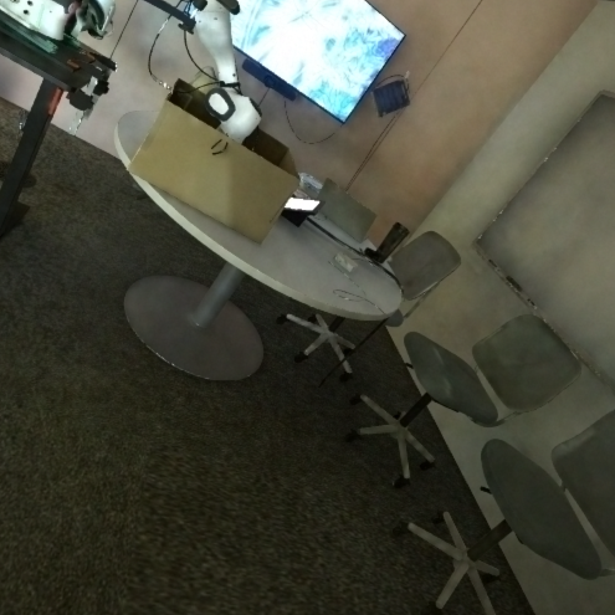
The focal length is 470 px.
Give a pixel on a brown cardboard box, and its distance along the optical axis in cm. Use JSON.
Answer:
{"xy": [247, 191], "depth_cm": 151.6}

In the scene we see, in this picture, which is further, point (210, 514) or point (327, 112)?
point (327, 112)

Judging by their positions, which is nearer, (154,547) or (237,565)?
(154,547)

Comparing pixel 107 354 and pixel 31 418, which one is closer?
pixel 31 418

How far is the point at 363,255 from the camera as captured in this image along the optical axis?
2.122 meters

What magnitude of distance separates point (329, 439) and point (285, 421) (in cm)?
24.6

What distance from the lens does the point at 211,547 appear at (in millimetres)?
1529

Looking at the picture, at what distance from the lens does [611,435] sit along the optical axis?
72.65 inches

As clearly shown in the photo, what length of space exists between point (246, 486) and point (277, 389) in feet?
1.987

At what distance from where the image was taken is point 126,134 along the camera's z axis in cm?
168.0

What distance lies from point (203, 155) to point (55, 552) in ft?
3.710

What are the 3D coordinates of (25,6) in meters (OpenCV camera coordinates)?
(-0.873, -0.934, 1.471)

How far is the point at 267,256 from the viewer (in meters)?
1.579

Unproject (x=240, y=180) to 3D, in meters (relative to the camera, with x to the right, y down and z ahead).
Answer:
(-0.212, -0.404, 1.494)

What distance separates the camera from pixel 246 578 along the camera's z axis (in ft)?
4.974

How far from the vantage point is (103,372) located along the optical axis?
180.8 centimetres

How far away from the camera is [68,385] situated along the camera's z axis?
1679 millimetres

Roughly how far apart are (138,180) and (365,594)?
62.82 inches
